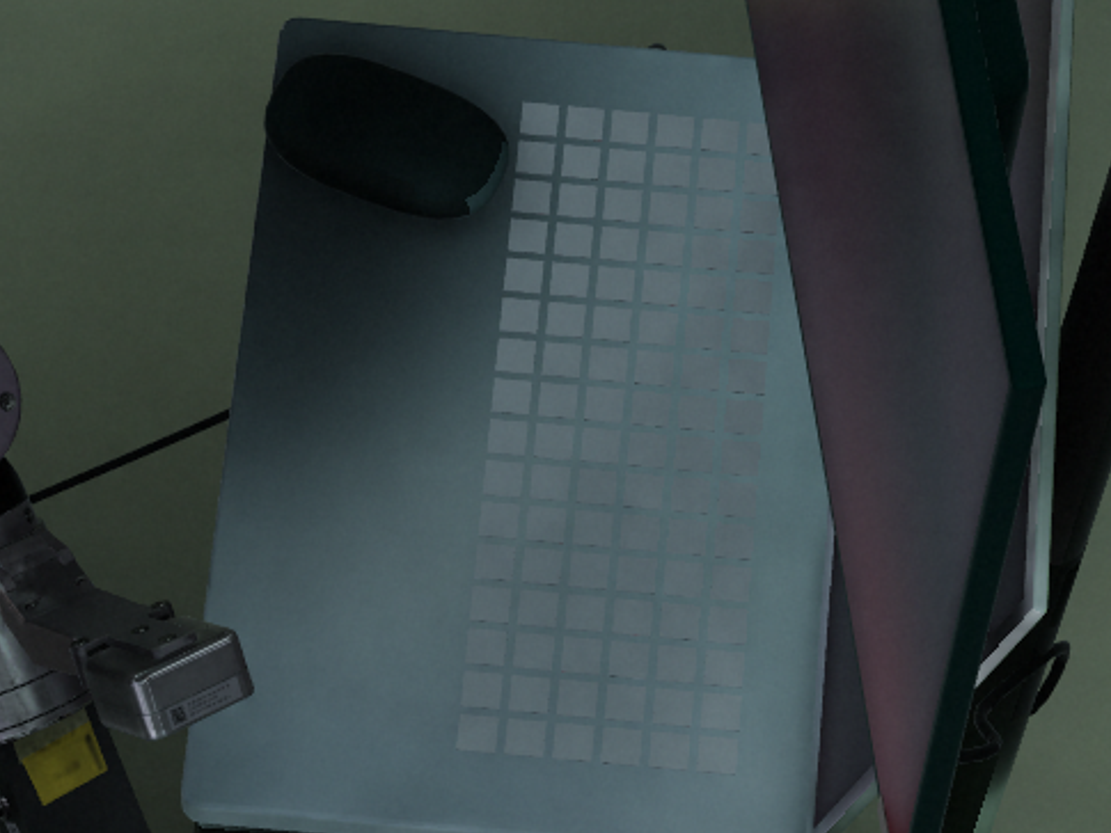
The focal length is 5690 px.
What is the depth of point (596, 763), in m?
2.180
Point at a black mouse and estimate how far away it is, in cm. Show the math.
Location: (356, 152)
Edge pixels: (272, 92), (501, 183)
Span in the image = √((501 - 272)² + (183 - 92)²) = 246 px
True span ≈ 10.0 cm
Distance = focal length × true span / span in the image = 5690 × 10.0 / 246 = 231.3 cm
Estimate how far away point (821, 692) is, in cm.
218.8
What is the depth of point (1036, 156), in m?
2.078
